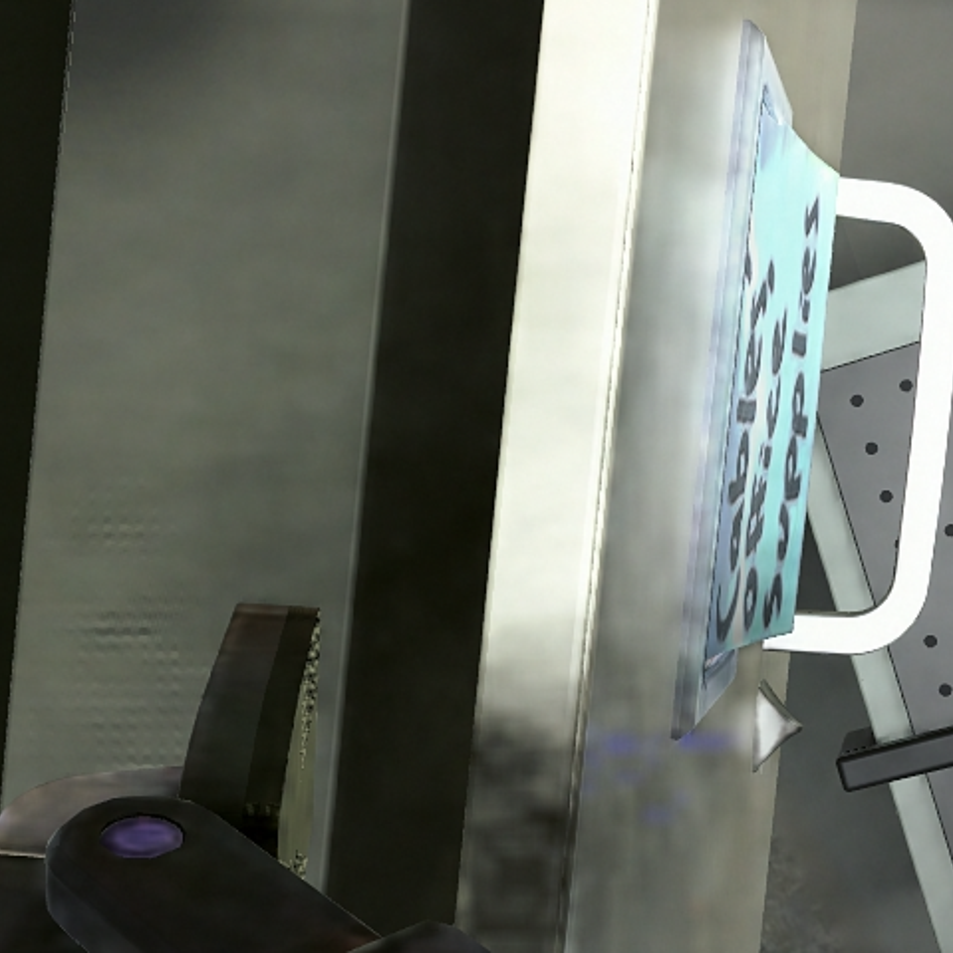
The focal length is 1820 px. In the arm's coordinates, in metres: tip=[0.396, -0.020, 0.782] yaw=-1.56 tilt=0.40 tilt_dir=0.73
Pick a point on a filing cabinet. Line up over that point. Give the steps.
Filing cabinet: pixel (622, 838)
Spot straight below the gripper: (898, 502)
Gap right in the image ≈ -0.015 m
Gap up in the image ≈ -0.020 m
Image right, in the arm's axes = (cos(yaw), sin(yaw)) = (cos(-1.56), sin(-1.56)) = (0.011, -1.000)
Image up, in the arm's axes = (-sin(yaw), cos(yaw)) = (1.000, 0.011)
Move = gap right × image right + gap up × image up = -0.015 × (0.011, -1.000) + (-0.020) × (1.000, 0.011) = (-0.020, 0.015) m
Target = tip + move = (0.396, -0.020) + (-0.020, 0.015) = (0.376, -0.005) m
Distance to move = √((-0.020)² + 0.015²) = 0.025 m
Already lined up (within 0.02 m)? 0.025 ≥ 0.02, so no
